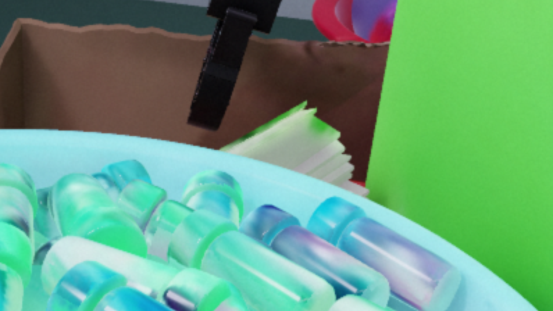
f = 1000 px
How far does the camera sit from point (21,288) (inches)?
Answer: I'd estimate 10.0 inches.
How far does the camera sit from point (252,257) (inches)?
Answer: I'd estimate 11.0 inches.
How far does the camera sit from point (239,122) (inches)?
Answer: I'd estimate 40.8 inches.
